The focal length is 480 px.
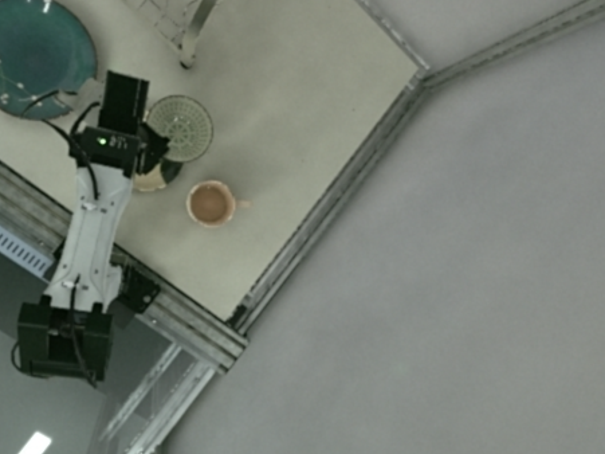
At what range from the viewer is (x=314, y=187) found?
41.27 inches

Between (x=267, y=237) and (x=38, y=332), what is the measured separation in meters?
0.57

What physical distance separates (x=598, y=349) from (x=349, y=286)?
467mm

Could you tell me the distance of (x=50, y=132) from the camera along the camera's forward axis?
0.90 m

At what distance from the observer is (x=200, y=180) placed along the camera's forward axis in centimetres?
98.0

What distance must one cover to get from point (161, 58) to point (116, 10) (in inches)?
4.45

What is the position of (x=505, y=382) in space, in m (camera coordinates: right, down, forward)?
(0.175, 0.135, 0.409)

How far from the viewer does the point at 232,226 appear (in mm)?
1002

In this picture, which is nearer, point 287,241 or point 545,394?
point 545,394

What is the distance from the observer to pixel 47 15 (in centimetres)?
87.5

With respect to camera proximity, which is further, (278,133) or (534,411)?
(278,133)

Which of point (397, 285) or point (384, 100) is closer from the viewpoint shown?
point (397, 285)

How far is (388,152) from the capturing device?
1.14 metres

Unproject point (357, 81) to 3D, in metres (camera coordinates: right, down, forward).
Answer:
(0.118, -0.311, 1.064)

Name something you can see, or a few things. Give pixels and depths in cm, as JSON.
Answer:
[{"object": "pink mug", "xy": [212, 211], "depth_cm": 98.3}]

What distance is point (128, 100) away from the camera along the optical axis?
63.9 centimetres

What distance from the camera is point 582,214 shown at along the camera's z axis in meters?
0.48

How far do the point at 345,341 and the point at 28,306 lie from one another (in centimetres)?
40.7
